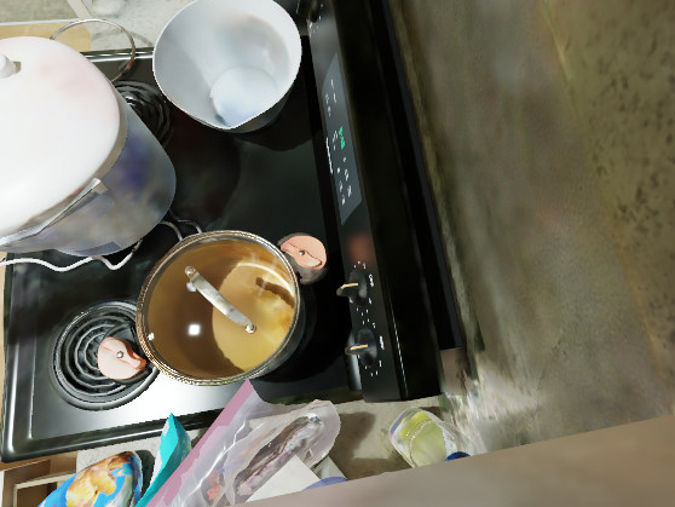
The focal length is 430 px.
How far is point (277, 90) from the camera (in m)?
0.89
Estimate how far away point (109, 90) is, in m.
0.60
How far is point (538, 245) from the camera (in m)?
0.35
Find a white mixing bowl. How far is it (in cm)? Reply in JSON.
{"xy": [237, 79], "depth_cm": 89.0}
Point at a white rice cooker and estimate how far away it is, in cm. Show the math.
Pixel: (38, 109)
Opposite edges: (44, 37), (44, 237)
Apparent size = 237 - 37 = 200 px
Actual size: about 28.2 cm
Distance = focal length * actual size / apparent size = 430 * 28.2 / 200 = 60.6 cm
